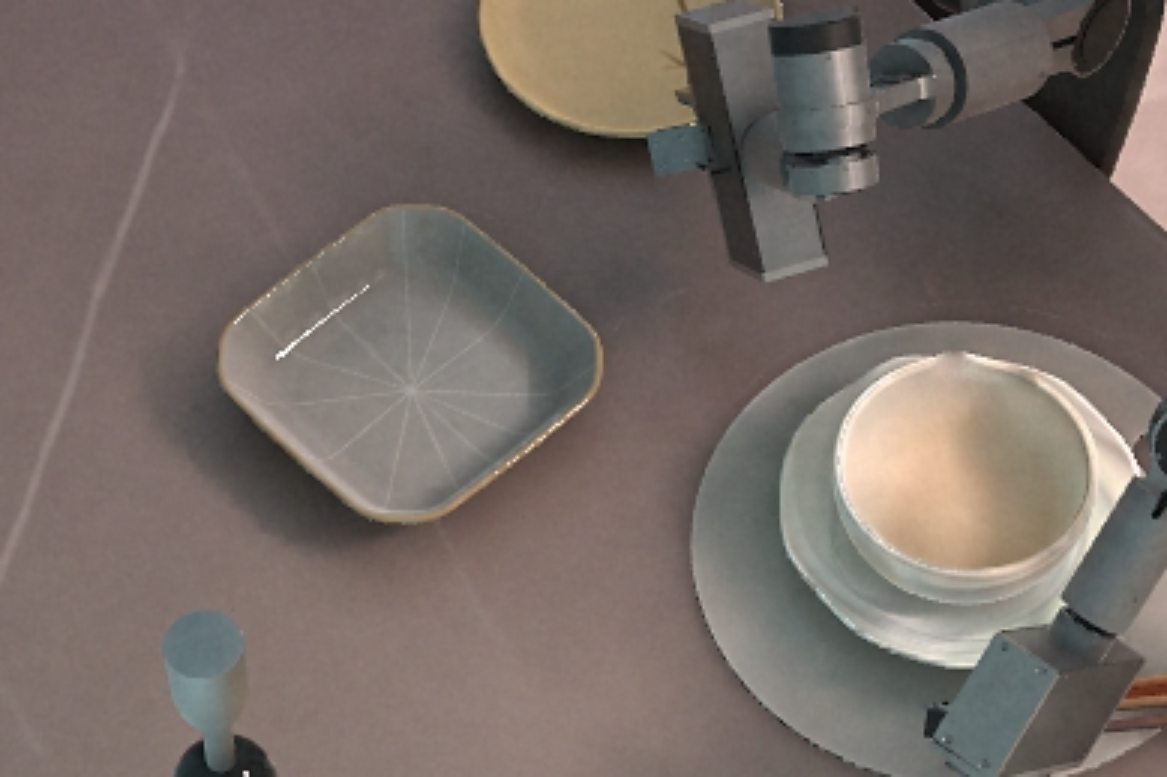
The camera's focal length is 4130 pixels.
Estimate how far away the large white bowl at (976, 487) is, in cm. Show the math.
Real size ≈ 15.8 cm
Edges: (834, 477), (1098, 477)
Apparent size = 1098 - 834 = 264 px
Depth = focal length * real size / apparent size = 4130 * 15.8 / 264 = 247.2 cm
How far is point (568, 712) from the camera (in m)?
2.489
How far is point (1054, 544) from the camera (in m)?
2.445
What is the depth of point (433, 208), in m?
2.622
